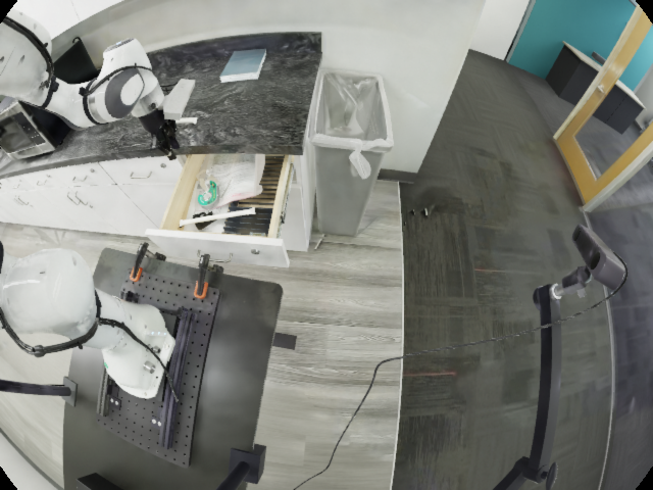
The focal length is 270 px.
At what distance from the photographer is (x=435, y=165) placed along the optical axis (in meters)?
1.82

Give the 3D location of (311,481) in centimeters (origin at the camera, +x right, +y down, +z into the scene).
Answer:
(-7.4, 118.5, 99.9)

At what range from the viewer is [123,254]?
2.109ft

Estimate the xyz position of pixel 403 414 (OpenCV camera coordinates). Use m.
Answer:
(0.391, 0.863, 1.155)

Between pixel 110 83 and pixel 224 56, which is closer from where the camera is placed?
pixel 110 83

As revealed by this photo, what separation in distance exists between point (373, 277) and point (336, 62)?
110.0 centimetres

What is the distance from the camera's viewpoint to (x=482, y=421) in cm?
111.4

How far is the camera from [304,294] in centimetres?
141.6

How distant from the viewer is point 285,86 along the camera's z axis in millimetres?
839

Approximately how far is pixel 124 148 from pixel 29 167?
31.51 inches

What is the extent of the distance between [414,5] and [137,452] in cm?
168.0

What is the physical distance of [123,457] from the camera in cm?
40.7

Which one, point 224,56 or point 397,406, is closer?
point 224,56

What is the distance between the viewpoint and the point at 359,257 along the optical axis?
1510 mm

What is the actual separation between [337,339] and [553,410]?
1.15 m

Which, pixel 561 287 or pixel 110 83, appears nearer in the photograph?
pixel 561 287

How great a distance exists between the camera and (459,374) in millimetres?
1237
